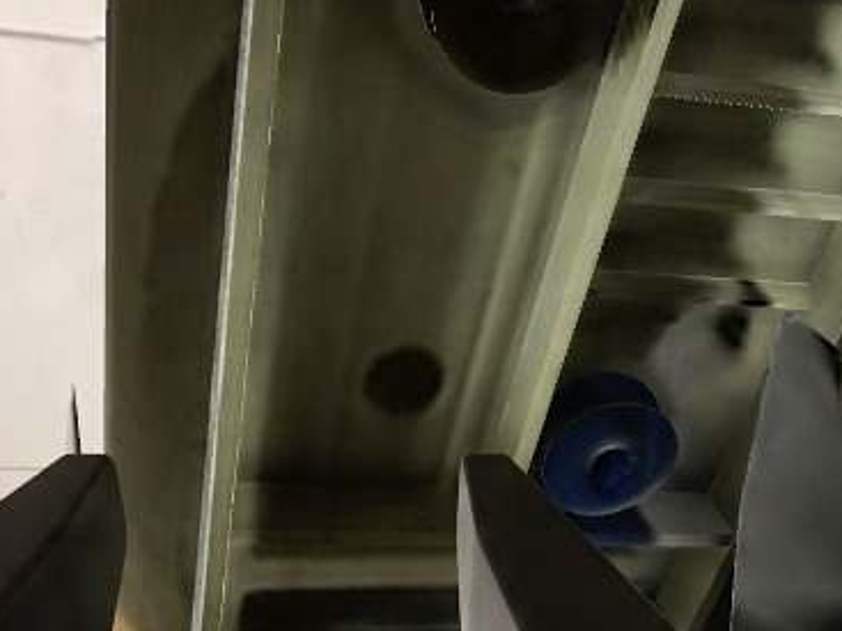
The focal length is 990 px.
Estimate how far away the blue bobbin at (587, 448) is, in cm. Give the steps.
True size ~ 2.0 cm
Endpoints: (541, 467), (666, 417)
Size in pixels = sqrt((666 - 541)**2 + (467 - 417)**2) = 135 px
Distance from the camera = focal length * true size / size in pixels = 990 * 2.0 / 135 = 14.7 cm
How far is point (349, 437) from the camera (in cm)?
14.9
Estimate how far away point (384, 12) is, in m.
0.112
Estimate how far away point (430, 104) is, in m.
0.119
